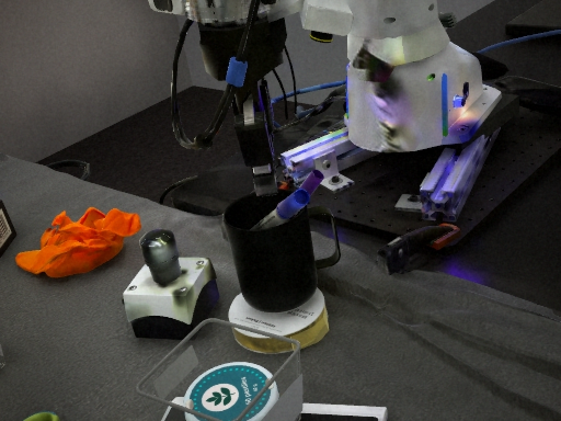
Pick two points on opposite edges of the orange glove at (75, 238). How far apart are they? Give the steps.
True span ≈ 8.2 cm
Edge pixels: (54, 217), (101, 264)
Span in pixels = √((101 − 54)² + (264 − 217)²) = 66 px
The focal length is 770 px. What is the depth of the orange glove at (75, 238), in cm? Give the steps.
Distance = focal length × true span ÷ span in pixels = 770 × 8.2 ÷ 66 = 95.7 cm
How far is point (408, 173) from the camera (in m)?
1.013
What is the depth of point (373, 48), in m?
0.899
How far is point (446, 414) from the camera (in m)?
0.650
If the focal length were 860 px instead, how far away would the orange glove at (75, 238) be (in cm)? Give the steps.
Distance = focal length × true span ÷ span in pixels = 860 × 8.2 ÷ 66 = 106.8 cm
